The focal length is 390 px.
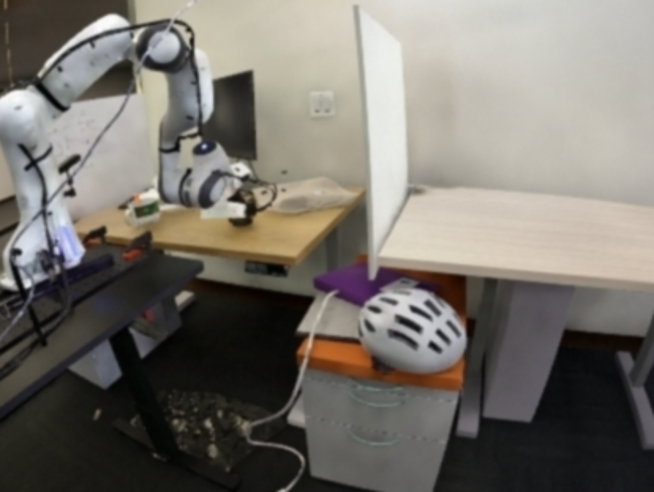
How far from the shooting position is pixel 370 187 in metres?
0.85

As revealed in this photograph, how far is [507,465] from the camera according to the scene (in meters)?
1.06

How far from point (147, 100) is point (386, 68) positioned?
1553 mm

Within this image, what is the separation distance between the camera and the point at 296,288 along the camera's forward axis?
2050mm

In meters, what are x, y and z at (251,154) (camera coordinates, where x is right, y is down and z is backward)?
(-0.284, -0.350, -1.422)

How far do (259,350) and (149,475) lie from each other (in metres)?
0.81

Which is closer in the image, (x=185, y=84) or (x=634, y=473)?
(x=185, y=84)

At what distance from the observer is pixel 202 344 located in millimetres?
1812

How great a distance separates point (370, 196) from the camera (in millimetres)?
855

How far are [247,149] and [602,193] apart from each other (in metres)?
1.47

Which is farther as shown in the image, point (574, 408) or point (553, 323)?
point (574, 408)

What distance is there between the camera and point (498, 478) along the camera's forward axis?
1.02 metres

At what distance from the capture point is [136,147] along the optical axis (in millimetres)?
1838

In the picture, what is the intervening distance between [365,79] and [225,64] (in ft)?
4.00

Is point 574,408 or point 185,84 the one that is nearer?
point 185,84

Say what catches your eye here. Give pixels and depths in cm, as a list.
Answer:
- pedestal (342, 413): 90.7 cm
- plastic bag (319, 187): 157.9 cm
- white helmet (433, 333): 75.0 cm

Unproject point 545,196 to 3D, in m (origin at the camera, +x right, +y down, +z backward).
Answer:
(0.863, -0.193, -1.346)

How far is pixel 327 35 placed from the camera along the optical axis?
148.4 centimetres
